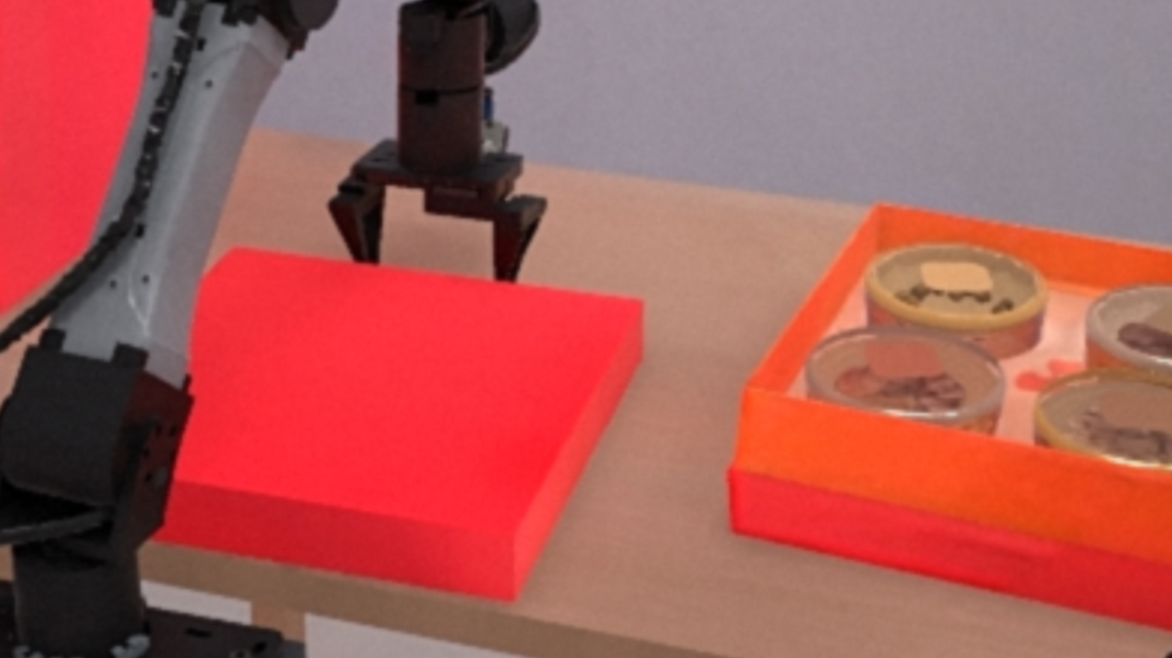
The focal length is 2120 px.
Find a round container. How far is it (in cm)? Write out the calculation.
Pixel: (976, 303)
Endpoints: (864, 290), (1049, 290)
Size in the image = 1049 - 864 = 185 px
Real size ≈ 11.3 cm
Distance from the camera = focal length · real size / size in the image = 2120 · 11.3 / 185 = 129.5 cm
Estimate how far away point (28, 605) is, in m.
1.045
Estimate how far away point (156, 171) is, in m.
1.081
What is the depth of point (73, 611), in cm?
103.9
